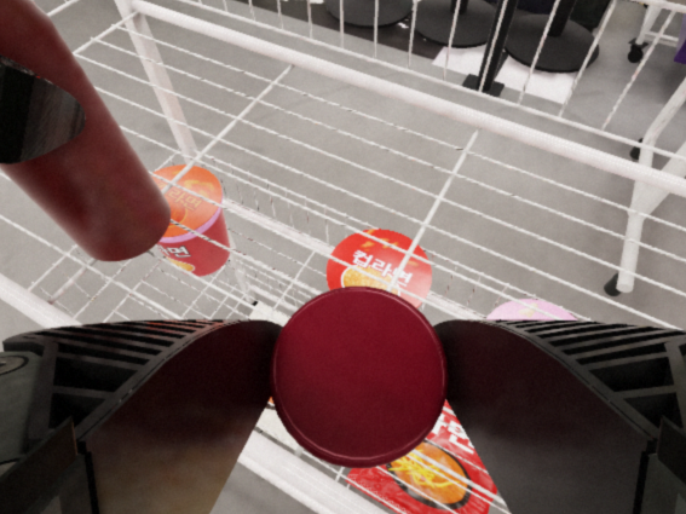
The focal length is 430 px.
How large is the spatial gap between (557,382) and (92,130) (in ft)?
0.618

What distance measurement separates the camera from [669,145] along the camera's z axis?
1107mm

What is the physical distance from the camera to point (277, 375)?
8.5 centimetres

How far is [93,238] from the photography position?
20.9 centimetres

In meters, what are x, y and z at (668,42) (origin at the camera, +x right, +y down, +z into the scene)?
(0.929, -0.611, 1.219)

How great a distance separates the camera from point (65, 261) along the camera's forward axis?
3.128 ft

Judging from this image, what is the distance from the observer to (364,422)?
8.1cm

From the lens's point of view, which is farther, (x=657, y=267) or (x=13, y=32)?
(x=657, y=267)

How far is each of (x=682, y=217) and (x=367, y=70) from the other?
2.976ft

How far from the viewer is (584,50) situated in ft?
4.236

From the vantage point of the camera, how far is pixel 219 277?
924mm

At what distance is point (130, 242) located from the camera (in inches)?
8.62

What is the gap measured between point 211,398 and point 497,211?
1.022 metres

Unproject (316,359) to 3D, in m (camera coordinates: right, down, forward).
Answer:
(-0.005, 0.020, 0.086)

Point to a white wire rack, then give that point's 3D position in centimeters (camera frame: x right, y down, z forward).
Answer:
(130, 15), at (-19.2, -21.8, 39.6)

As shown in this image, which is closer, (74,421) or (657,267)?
(74,421)

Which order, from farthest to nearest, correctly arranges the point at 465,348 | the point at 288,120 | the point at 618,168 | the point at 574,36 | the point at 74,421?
the point at 574,36 > the point at 288,120 > the point at 618,168 > the point at 465,348 > the point at 74,421

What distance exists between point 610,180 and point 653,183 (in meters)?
0.912
